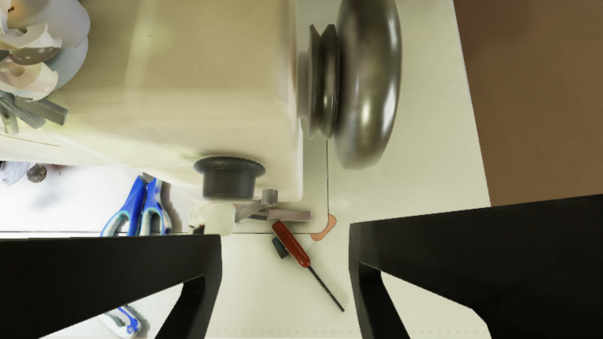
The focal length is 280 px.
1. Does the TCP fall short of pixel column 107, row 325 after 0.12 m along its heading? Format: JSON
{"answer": true}
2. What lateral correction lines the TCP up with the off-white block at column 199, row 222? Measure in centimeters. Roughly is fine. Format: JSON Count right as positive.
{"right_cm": -9}
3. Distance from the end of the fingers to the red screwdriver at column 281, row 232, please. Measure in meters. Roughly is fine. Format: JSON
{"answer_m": 0.24}
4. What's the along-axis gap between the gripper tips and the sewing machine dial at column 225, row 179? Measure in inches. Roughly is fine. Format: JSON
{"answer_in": 4}
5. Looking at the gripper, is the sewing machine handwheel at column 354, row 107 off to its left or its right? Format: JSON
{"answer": "right"}
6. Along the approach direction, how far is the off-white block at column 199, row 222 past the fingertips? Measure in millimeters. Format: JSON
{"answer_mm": 177}
